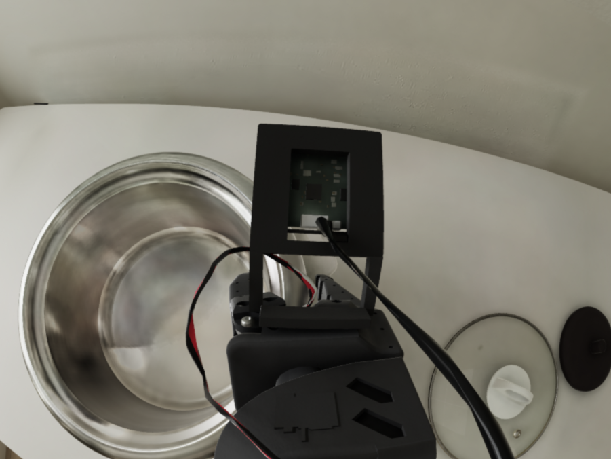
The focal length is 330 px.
**The spot at pixel (397, 11) is how far from the spot at pixel (148, 89) in inches?**
17.6 inches

**Could you estimate how far the spot at pixel (118, 401) is from the camera in inches?**
8.2 inches

**Judging by depth only, is the spot at pixel (397, 11) nearer to the viewer than the spot at pixel (574, 168)?**
yes

**Estimate the distance from the camera to the spot at pixel (138, 369). [inches]**
10.1 inches

